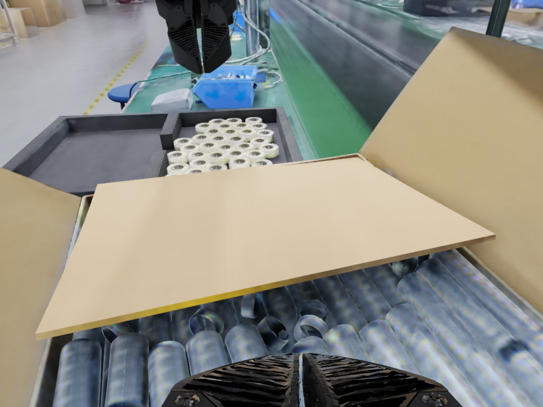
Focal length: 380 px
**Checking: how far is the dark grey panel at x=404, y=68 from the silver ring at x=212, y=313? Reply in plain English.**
45.0 in or so.

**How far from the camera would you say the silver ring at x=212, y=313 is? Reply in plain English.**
Estimated at 8.0 in.

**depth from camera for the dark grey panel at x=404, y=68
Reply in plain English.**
I'd estimate 45.2 in.

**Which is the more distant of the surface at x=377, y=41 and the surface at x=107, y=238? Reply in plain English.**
The surface at x=377, y=41, it's more distant.

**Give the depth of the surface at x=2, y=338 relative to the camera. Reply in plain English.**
7.1 in from the camera.

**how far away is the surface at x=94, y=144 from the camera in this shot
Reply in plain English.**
27.2 in.

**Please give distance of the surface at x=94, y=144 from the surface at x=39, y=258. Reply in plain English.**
Straight line: 20.1 in.

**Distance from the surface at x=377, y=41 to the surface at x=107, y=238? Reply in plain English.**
Estimated: 64.2 in.

